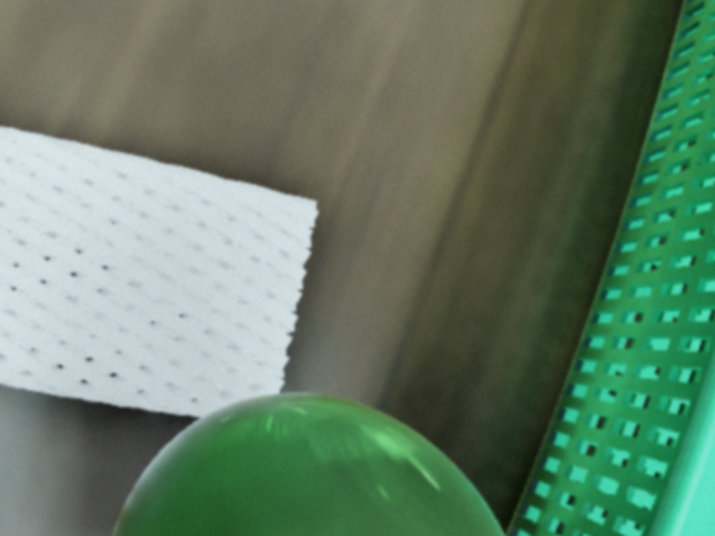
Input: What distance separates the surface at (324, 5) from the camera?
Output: Around 23.3 cm.
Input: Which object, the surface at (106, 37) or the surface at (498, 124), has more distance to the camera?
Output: The surface at (498, 124).
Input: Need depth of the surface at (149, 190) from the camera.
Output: It's about 20.7 cm away.
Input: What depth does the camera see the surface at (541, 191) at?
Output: The camera is 25.7 cm from the surface at (541, 191).
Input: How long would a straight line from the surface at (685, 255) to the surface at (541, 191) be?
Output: That's roughly 5.6 cm.
